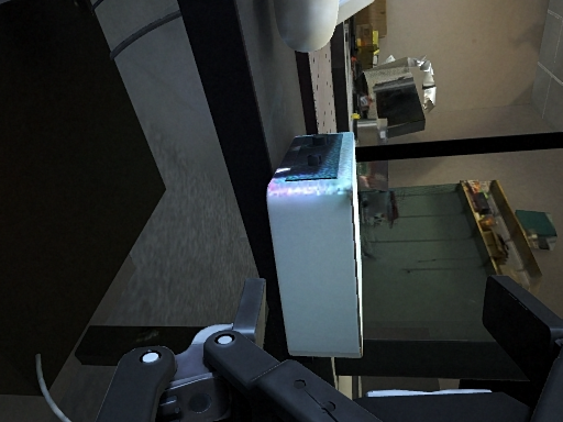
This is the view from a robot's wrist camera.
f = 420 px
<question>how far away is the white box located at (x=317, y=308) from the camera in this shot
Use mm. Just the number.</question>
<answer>230</answer>
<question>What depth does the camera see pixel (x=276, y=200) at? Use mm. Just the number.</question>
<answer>210</answer>
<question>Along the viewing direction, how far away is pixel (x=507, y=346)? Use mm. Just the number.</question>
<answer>143</answer>
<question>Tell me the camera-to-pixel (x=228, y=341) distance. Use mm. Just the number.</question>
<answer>112</answer>
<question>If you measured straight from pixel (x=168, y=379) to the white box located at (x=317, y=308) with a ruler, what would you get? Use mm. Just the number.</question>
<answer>137</answer>
